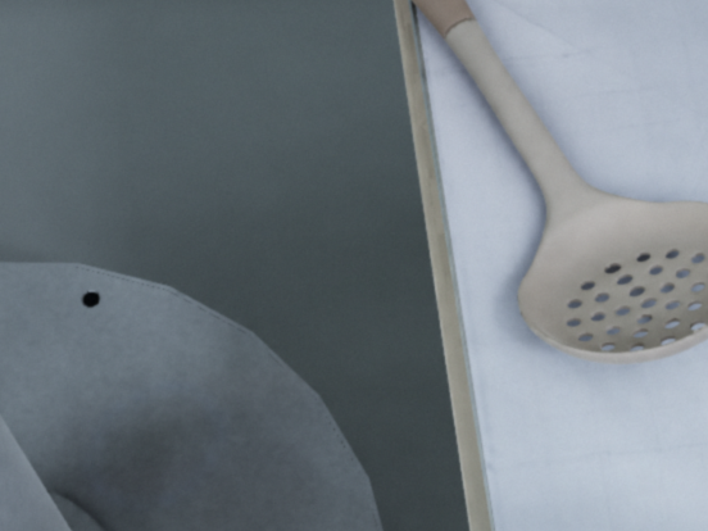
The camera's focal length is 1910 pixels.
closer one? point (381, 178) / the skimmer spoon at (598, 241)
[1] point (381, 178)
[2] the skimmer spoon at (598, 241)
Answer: 2
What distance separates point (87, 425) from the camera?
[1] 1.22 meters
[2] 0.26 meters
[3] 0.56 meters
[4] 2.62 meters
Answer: 1
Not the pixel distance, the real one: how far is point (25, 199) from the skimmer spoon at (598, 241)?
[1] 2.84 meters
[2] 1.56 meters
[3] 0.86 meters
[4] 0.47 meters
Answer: 3
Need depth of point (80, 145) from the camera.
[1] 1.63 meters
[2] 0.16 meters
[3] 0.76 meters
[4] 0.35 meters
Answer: 1
